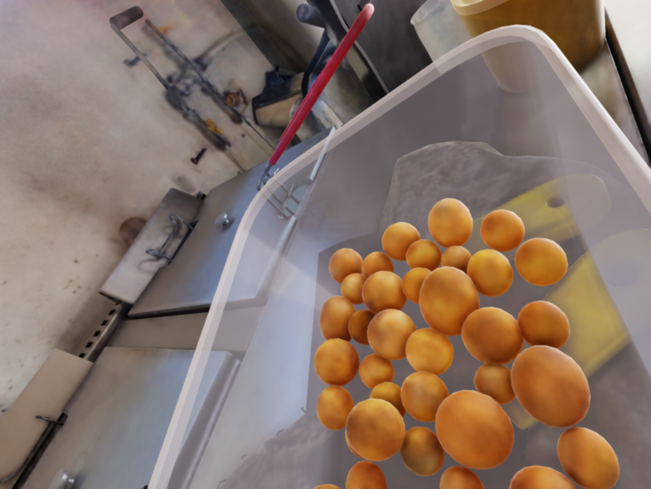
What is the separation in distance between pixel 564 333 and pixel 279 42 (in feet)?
3.936

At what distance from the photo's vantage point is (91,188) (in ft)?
2.210

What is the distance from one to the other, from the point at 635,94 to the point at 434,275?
0.569 ft

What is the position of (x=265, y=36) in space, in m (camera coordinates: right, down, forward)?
(-0.182, -0.628, 1.058)

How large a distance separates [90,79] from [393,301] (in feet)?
2.679

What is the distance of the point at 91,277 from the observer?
2.124 feet

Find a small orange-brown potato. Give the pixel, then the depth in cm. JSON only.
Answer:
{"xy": [590, 450], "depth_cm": 10.7}

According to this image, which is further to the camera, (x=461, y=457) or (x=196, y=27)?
(x=196, y=27)

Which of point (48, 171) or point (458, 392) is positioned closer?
point (458, 392)

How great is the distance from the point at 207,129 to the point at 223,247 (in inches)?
19.89

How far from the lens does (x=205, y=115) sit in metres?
0.900

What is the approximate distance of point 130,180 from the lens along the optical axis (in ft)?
2.402

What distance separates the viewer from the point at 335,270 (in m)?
0.230

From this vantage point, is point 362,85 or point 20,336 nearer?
point 20,336

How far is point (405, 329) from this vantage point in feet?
0.561

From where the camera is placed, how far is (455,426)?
0.412 feet

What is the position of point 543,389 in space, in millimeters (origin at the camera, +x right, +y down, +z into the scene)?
(73, 48, 116)

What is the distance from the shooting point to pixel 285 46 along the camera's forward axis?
43.95 inches
